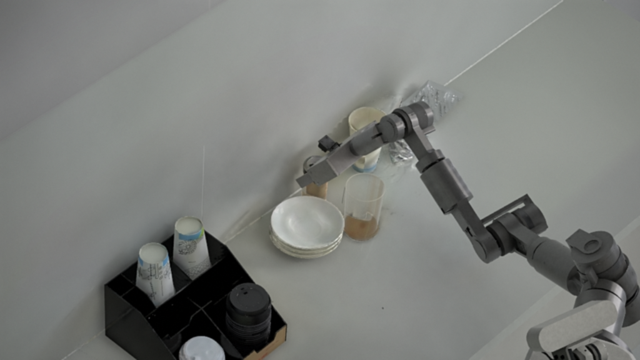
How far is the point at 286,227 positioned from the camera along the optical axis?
4389mm

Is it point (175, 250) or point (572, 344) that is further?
point (175, 250)

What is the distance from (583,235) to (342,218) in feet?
2.526

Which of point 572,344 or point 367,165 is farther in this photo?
point 367,165

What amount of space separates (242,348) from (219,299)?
0.151 meters

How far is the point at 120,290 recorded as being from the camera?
4.143m

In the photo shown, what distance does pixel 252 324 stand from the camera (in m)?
4.110

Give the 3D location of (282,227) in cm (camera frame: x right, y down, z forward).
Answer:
(-8.0, 10.3, 438.3)

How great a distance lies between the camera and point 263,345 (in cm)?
417.4

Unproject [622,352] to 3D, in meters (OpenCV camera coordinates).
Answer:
(0.520, 0.297, 3.507)

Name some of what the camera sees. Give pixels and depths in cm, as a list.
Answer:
- round white dish [292, 217]: 441.0 cm
- clear cup [363, 210]: 436.9 cm

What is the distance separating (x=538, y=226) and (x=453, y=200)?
0.591ft

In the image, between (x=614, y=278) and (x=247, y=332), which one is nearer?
(x=614, y=278)

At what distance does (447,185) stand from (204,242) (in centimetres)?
51.1

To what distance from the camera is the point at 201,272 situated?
4190 mm

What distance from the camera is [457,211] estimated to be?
411.8cm

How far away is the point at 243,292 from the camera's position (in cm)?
412.5

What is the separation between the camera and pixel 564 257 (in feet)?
12.893
